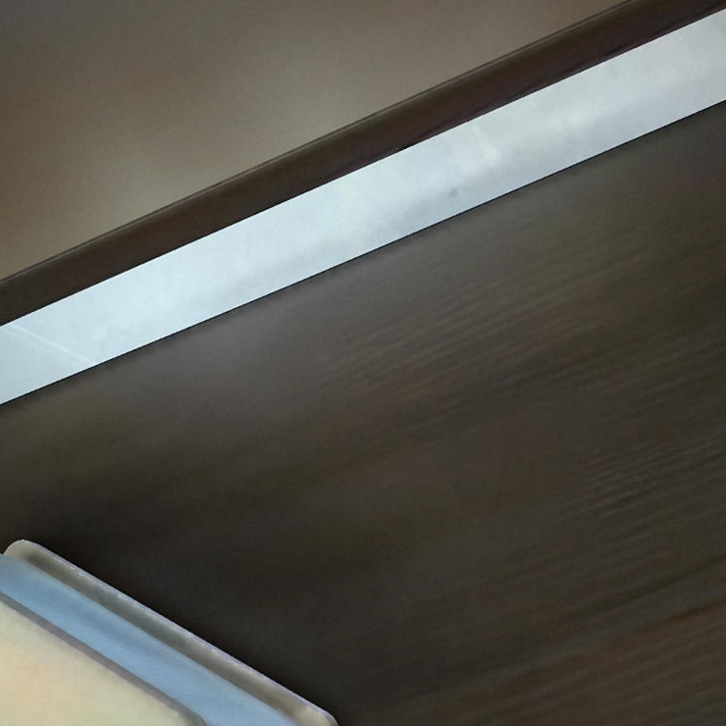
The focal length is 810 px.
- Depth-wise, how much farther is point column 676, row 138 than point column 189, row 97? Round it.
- 10 cm
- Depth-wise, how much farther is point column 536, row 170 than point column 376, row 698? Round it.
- 90 cm
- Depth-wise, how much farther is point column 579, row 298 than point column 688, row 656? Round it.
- 6 cm
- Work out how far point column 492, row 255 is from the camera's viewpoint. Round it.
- 32 cm
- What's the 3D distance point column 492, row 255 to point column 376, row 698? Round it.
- 17 cm
